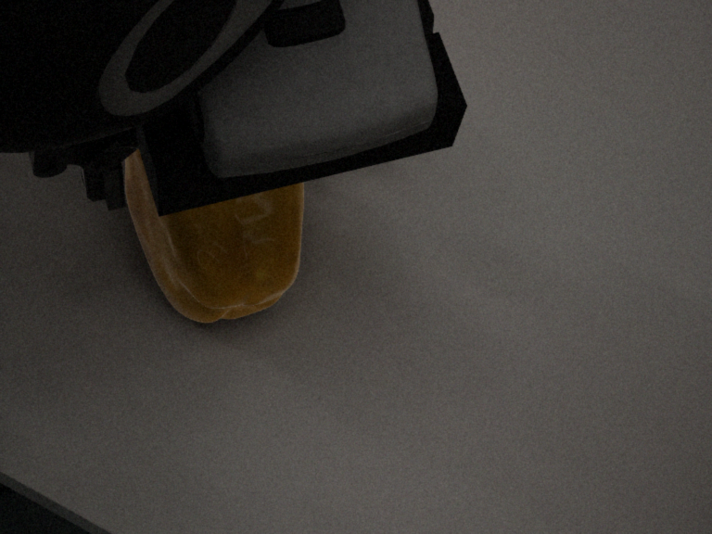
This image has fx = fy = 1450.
Which is the more faraway one, pixel x=49, y=190 or pixel x=159, y=115?
=> pixel x=49, y=190
I want to know how far pixel x=536, y=133 is from the camera.
=> approx. 26.0 inches
What's the distance from my viewpoint to pixel x=674, y=294?
=> approx. 25.1 inches
